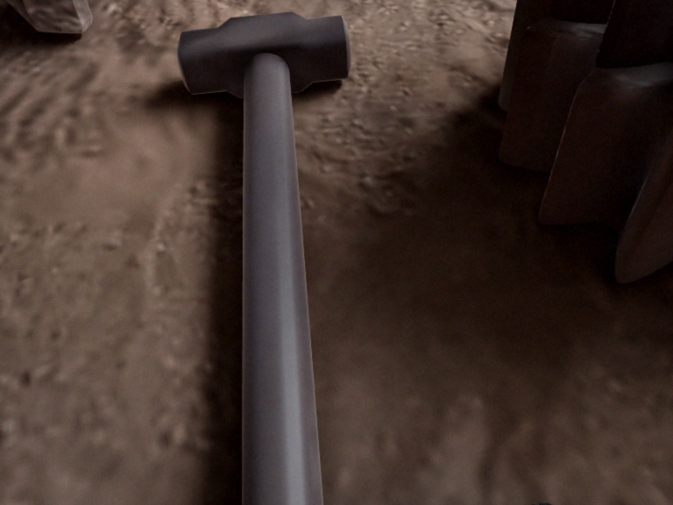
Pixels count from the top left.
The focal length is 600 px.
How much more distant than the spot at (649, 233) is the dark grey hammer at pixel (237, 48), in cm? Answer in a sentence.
The dark grey hammer at pixel (237, 48) is 7.6 cm farther back.
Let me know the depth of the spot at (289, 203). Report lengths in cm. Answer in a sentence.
I'd estimate 20.7 cm.
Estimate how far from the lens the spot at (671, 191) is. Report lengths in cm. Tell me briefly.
About 16.8 cm from the camera.
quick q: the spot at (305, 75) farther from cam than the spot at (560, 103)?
Yes.
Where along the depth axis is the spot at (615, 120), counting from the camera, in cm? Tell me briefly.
Looks like 18.3 cm.
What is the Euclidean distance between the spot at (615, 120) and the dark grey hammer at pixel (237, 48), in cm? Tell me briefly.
Roughly 15.4 cm in a straight line.
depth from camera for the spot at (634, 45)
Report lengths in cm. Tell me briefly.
Looks like 17.5 cm.
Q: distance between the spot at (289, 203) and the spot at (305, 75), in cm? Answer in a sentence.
I get 8.9 cm.
